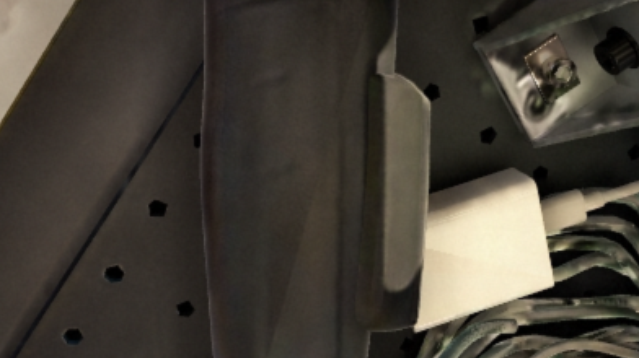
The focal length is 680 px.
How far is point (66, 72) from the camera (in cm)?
19.7
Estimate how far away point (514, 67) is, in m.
0.205
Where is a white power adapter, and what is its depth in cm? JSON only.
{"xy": [502, 251], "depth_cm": 20.9}
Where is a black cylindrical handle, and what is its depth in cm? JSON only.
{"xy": [295, 101], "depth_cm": 15.5}
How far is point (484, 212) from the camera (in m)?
0.204
